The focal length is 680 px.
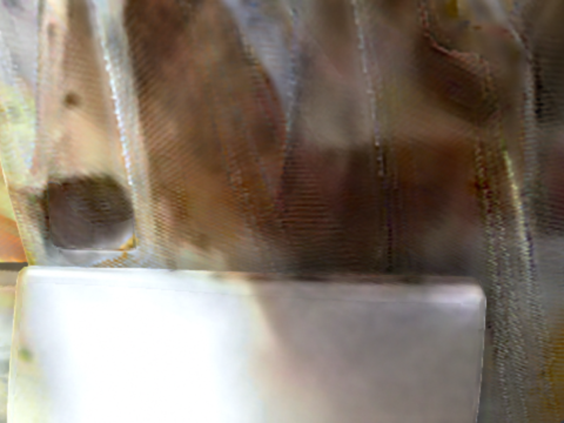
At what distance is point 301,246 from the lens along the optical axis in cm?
11.4

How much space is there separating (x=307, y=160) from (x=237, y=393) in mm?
42

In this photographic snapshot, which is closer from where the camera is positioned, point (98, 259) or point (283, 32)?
point (283, 32)

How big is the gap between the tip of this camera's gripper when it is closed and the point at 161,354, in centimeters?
2.3

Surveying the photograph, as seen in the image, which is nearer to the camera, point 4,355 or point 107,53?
point 107,53

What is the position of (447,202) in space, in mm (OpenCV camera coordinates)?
(26, -1, 109)

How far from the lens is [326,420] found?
4.60 inches

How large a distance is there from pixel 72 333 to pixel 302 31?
0.06 metres

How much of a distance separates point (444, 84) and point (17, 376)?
0.08 m

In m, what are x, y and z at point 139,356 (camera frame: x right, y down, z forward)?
(-0.024, 0.024, 0.113)

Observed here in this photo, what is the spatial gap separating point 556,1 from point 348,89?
0.03 meters

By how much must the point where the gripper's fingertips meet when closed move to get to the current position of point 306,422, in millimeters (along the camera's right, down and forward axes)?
(7, -2, 9)

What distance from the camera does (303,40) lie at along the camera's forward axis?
9.6cm

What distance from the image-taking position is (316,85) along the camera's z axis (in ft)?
0.32

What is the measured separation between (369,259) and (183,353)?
3.5 cm

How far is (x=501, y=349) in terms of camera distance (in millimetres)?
131

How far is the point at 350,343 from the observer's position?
0.371 feet

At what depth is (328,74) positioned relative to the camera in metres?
0.10

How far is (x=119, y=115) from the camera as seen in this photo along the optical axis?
101mm

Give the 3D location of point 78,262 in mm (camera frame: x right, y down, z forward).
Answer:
(-35, 9, 117)

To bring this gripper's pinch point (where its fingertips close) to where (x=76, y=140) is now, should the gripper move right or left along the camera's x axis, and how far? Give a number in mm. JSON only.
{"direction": "left", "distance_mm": 29}

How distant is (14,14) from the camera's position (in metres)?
0.10

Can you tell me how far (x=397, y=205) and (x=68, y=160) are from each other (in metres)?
0.05
